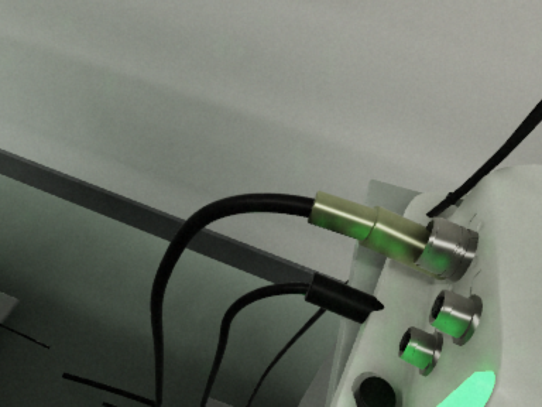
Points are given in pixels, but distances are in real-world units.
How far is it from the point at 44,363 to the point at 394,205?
77.1cm

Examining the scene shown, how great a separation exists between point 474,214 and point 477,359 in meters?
0.087

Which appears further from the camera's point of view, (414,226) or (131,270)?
(131,270)

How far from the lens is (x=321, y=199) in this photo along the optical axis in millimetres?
196

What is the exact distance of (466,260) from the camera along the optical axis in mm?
177

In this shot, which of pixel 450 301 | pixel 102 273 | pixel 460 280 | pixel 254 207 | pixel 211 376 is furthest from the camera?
pixel 102 273

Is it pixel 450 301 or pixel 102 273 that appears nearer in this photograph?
pixel 450 301

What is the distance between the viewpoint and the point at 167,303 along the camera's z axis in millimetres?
904

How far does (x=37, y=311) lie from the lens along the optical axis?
2.794 ft

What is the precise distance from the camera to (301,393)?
822 mm

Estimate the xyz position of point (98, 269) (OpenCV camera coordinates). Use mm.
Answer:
(-377, 143, 933)

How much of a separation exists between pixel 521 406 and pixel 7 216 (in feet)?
3.642

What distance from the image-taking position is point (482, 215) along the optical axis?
190 mm

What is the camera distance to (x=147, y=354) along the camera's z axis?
828 mm

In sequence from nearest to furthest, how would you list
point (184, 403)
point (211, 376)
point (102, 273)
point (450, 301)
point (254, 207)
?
point (450, 301), point (254, 207), point (211, 376), point (184, 403), point (102, 273)

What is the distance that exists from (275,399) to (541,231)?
75.5 cm

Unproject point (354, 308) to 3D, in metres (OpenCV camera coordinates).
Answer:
(0.040, 0.050, 0.209)

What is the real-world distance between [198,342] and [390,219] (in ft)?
2.433

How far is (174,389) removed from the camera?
0.793 m

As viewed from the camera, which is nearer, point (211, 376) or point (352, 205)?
point (352, 205)

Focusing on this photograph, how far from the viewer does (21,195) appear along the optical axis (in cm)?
103.6

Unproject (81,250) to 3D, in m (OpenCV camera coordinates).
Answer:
(-0.426, 0.106, 0.957)

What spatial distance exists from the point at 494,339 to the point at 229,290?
33.31 inches
